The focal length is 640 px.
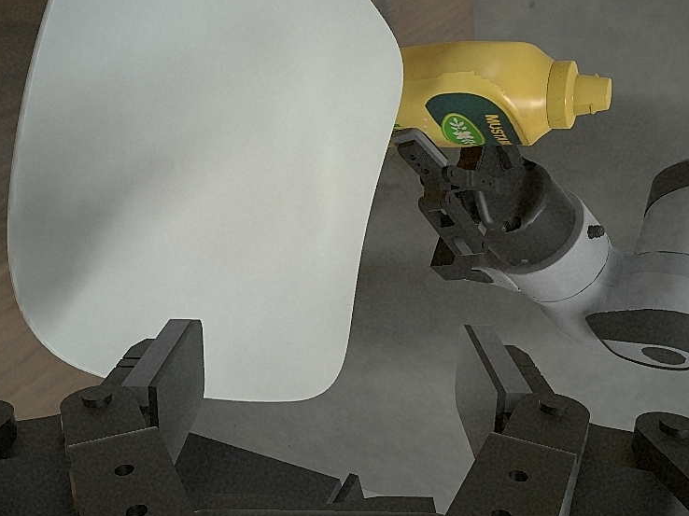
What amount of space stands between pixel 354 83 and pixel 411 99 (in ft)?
0.24

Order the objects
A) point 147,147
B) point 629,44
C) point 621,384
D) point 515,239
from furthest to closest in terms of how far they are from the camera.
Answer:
point 621,384
point 629,44
point 515,239
point 147,147

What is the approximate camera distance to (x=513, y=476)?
0.277 ft

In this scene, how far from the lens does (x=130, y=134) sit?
22.2cm

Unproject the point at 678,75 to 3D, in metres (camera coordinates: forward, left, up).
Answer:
(0.661, -0.346, 0.190)

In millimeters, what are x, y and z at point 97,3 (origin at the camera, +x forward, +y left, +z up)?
(197, 76, 78)

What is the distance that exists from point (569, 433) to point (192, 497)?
0.53 metres

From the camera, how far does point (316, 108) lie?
323mm

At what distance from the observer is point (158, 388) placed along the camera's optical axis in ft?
0.39

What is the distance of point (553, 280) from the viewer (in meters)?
0.52

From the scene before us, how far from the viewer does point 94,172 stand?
0.20 meters

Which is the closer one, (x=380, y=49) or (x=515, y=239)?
(x=380, y=49)

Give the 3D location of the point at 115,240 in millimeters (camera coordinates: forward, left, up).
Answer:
(215, 77, 6)

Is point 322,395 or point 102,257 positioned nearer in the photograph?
point 102,257

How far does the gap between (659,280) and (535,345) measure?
459 millimetres

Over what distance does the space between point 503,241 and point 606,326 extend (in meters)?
0.12

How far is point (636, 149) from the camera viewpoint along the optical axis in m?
0.72

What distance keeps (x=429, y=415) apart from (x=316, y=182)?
34.42 inches

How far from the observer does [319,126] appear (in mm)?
328

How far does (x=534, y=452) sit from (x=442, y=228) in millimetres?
374

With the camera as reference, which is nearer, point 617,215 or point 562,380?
point 617,215

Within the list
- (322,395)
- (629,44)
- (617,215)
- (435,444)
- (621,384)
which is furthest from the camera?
(322,395)

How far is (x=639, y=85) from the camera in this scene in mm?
683
